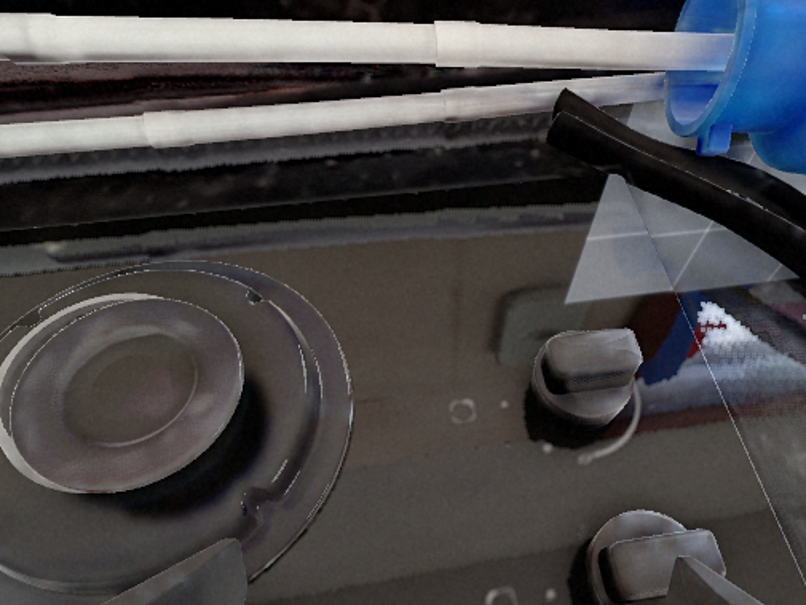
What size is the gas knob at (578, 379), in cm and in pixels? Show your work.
True size ≈ 3.7 cm
Edge pixels: (531, 379), (635, 379)
Apparent size = 635 - 531 = 104 px
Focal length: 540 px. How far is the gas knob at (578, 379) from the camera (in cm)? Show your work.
Distance = focal length * true size / apparent size = 540 * 3.7 / 104 = 19.2 cm
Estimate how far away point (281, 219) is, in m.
0.25
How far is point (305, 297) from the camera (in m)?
0.23
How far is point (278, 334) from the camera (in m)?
0.20
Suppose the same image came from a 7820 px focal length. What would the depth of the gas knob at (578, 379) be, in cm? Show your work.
Distance = focal length * true size / apparent size = 7820 * 3.7 / 104 = 278.2 cm
